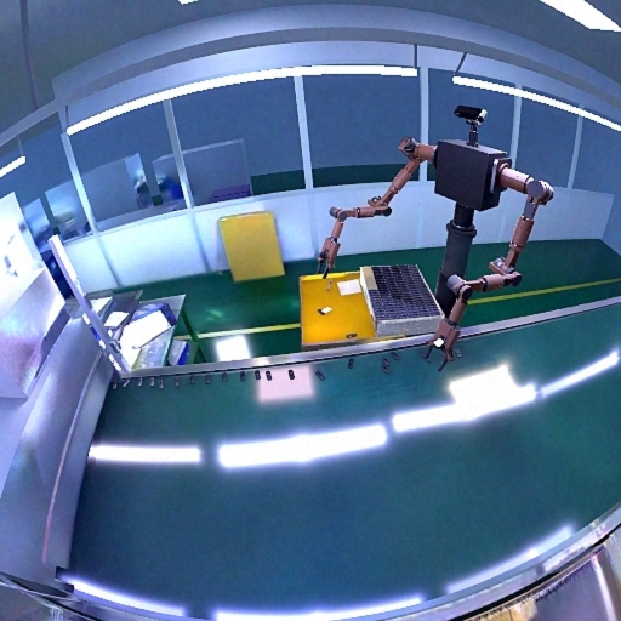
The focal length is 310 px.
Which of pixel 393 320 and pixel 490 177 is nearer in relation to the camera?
pixel 490 177

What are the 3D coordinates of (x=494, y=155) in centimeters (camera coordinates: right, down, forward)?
(77.0, -64.8, 102.2)

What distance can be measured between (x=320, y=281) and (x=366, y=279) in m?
0.325

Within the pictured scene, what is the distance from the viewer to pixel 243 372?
54.95 inches

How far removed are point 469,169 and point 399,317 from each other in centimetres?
77.0

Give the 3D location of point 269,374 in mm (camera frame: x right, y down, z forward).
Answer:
(-185, 291, 1381)

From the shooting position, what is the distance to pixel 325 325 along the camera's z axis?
1.619 meters

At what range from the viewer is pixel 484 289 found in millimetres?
1029

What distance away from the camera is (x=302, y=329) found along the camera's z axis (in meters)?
1.611

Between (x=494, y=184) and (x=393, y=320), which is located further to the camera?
(x=393, y=320)

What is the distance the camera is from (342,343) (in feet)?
4.884

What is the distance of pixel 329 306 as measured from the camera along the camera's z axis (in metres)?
1.739

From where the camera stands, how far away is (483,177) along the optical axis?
1.077m

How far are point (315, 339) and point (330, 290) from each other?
1.353ft

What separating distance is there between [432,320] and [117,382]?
5.461ft

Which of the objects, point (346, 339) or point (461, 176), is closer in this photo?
point (461, 176)

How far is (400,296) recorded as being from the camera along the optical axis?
1.580 metres
